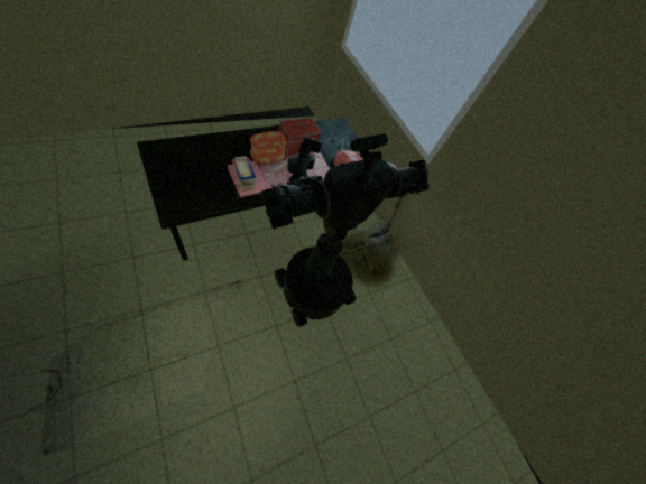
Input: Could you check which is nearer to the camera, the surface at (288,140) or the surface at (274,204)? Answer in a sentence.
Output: Comparing the surface at (288,140) with the surface at (274,204), the nearer to the camera is the surface at (274,204).
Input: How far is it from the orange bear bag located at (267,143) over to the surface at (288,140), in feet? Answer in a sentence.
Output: The direct distance between the orange bear bag located at (267,143) and the surface at (288,140) works out to 0.6 feet.
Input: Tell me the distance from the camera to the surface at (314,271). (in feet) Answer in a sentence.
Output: The estimated depth of the surface at (314,271) from the camera is 6.6 feet.
